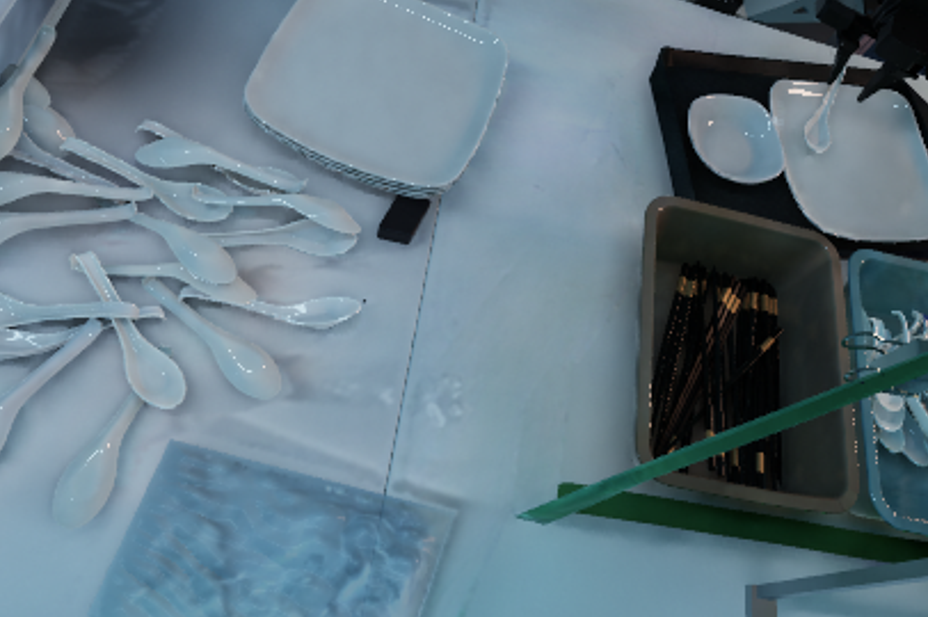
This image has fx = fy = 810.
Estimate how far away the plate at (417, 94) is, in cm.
84.1
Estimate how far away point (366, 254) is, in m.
0.82
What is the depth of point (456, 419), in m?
0.78
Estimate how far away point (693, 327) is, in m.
0.88
